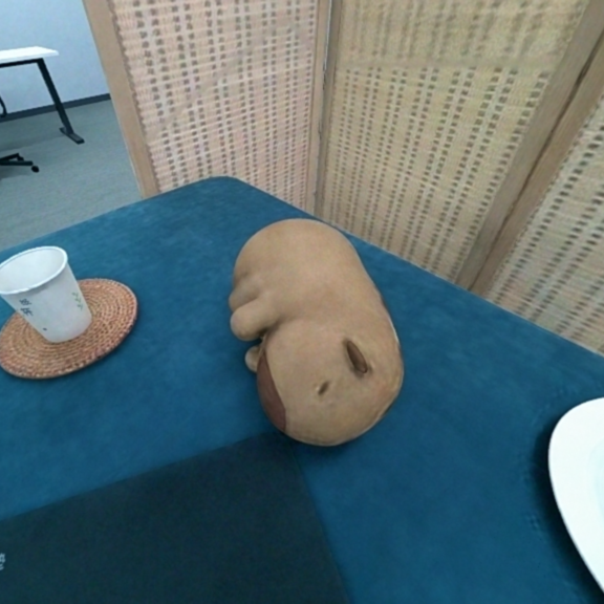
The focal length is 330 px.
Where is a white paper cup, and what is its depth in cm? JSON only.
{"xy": [33, 274], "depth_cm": 35.9}
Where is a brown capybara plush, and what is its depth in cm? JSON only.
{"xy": [348, 373], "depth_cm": 21.5}
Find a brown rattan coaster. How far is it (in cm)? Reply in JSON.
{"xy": [57, 359], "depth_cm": 34.5}
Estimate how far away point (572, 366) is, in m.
0.314
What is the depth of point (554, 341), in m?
0.336
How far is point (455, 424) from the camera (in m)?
0.279
